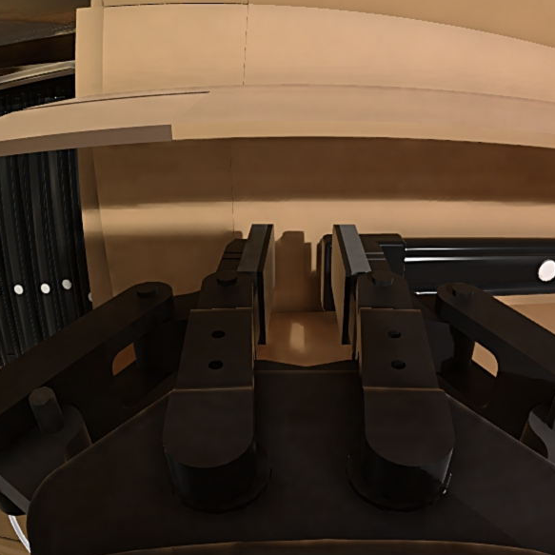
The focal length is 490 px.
Checking: how far is the spot at column 151, row 240 from the spot at column 282, row 94 in cm?
10.9

What's the range from the camera to the spot at column 151, row 240 in cm?
20.1

Say whether the spot at column 330, row 130 sits closer to the lens than the spot at column 282, row 94 does.
yes

Find the depth of the spot at column 69, row 343. Use cm.
9.3

The spot at column 75, row 433 and the spot at column 57, row 91: how much farther off is the second one in cm?
32.1

Find the depth of the spot at column 519, row 335. Use cm.
9.1

how far the spot at column 57, row 91 from the spot at column 330, row 130
Use cm.
41.5

distance the spot at column 69, row 343 and the spot at column 75, row 433
Use cm.
2.0

